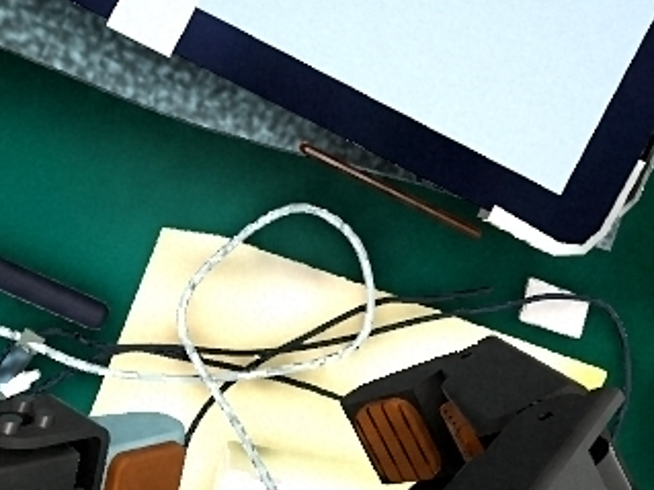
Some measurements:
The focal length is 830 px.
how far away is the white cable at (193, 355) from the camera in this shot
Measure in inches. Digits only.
11.5
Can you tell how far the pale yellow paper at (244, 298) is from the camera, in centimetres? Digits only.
30.4
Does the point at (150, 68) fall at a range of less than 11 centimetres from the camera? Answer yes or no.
No
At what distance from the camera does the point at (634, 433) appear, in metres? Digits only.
0.341
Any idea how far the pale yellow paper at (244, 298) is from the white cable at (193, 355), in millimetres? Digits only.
29
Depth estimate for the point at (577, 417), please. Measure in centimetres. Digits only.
10.9
